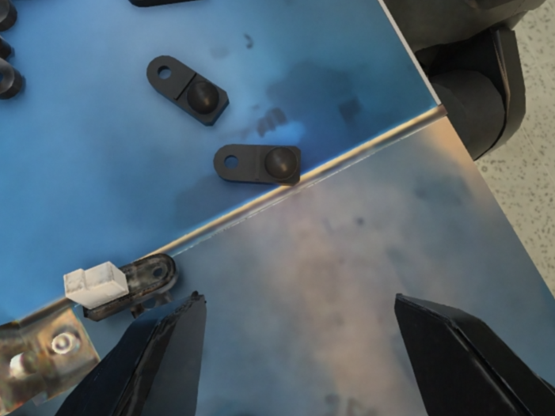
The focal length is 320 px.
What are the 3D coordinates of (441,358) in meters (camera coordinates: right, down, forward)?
(0.036, 0.034, 0.070)

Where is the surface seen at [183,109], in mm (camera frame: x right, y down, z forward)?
(-50, -50, 165)

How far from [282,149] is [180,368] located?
0.111 metres

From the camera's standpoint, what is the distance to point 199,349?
8.5cm

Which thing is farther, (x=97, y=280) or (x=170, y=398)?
(x=97, y=280)

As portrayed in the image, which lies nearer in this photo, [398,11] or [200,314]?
[200,314]

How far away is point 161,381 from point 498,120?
1.076 feet

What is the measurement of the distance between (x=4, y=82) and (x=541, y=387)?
0.740 ft

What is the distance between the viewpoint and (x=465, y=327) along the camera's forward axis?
6.6 cm

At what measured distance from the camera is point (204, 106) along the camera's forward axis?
0.156m

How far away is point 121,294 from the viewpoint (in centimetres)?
13.8

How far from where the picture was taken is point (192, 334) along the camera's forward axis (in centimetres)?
7.9

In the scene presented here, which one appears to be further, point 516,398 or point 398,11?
point 398,11

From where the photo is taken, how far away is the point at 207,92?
0.156 metres

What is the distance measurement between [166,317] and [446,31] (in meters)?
0.303

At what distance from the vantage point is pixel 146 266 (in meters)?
0.149

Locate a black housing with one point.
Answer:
[277,171]

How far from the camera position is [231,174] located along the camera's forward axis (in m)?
0.157
